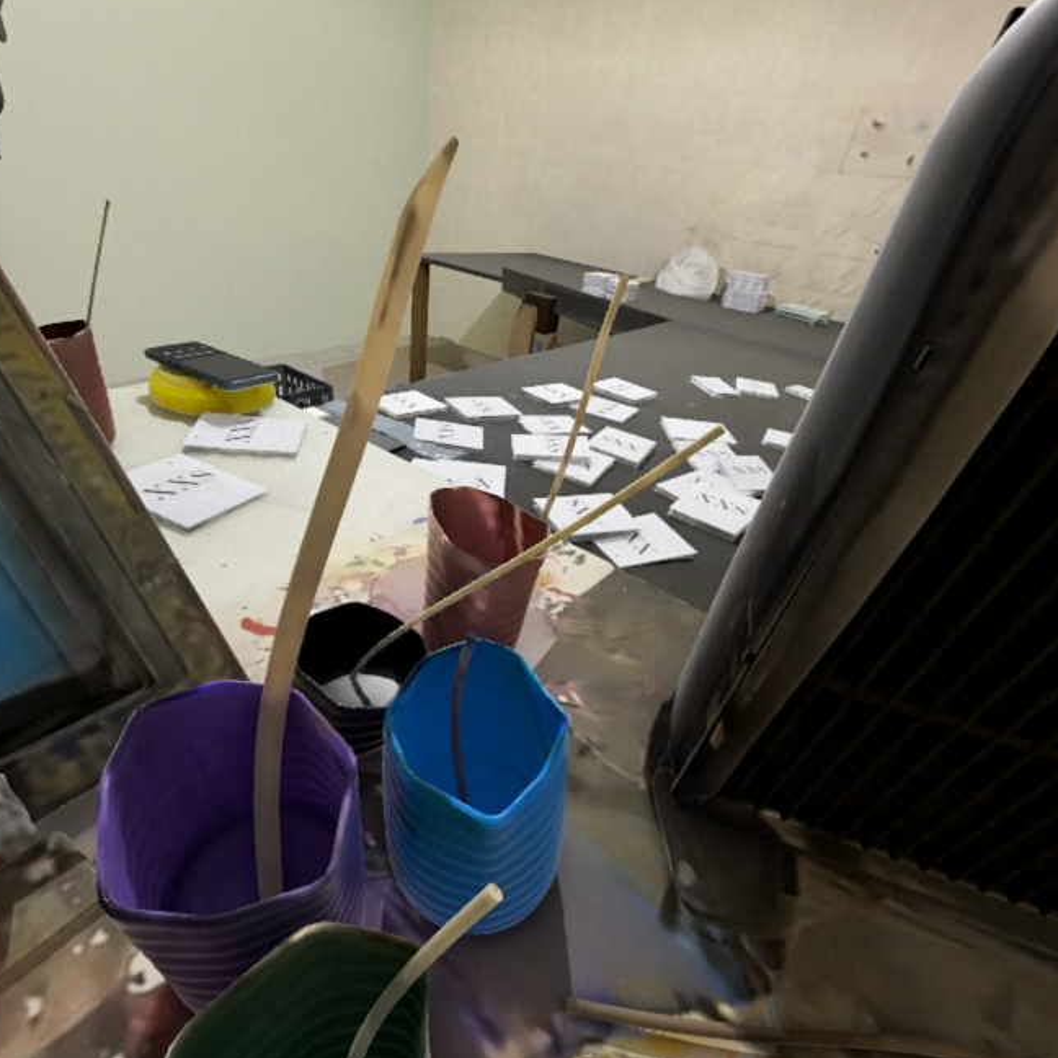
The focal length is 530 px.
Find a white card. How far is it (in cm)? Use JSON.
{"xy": [443, 431], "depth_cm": 84.5}
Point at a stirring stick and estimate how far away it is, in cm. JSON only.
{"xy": [391, 286], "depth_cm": 17.0}
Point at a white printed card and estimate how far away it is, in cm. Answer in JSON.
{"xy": [167, 487], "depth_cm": 48.2}
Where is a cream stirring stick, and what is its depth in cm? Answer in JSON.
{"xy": [374, 1017], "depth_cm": 13.0}
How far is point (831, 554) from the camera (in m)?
0.182
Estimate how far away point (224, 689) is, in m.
0.184
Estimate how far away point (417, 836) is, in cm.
19.2
